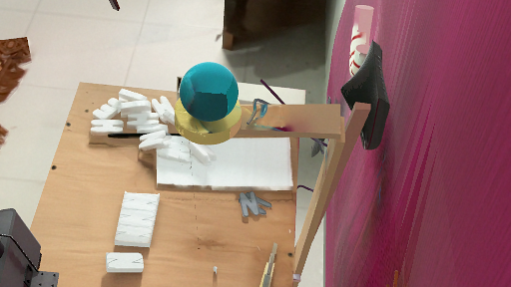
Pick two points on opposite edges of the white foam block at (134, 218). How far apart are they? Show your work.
Real size ≈ 6.6 cm
Endpoints: (119, 215), (154, 222)
Size in the image = √((154 - 119)² + (222 - 215)²) = 36 px
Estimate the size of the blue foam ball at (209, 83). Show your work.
Real size ≈ 8.3 cm
Endpoints: (209, 61), (209, 121)
Size in the image = 121 - 61 = 60 px
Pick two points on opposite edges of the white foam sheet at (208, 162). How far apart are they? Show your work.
Real size ≈ 26.6 cm
Endpoints: (156, 162), (291, 164)
Size in the image = √((291 - 156)² + (164 - 162)²) = 135 px
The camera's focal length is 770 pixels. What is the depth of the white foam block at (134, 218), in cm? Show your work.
Depth = focal length · real size / size in the image = 770 · 6.6 / 36 = 141.2 cm
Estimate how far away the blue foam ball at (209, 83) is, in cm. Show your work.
Depth = focal length · real size / size in the image = 770 · 8.3 / 60 = 106.5 cm
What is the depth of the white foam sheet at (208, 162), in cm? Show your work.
Depth = focal length · real size / size in the image = 770 · 26.6 / 135 = 151.7 cm
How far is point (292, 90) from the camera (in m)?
1.59
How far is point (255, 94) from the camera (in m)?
1.57
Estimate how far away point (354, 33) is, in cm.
151.4
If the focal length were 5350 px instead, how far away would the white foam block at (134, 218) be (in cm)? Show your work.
Depth = focal length · real size / size in the image = 5350 · 6.6 / 36 = 980.8 cm
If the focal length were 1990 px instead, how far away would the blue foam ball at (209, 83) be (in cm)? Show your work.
Depth = focal length · real size / size in the image = 1990 · 8.3 / 60 = 275.3 cm
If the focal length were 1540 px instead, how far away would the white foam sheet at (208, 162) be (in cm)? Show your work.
Depth = focal length · real size / size in the image = 1540 · 26.6 / 135 = 303.4 cm
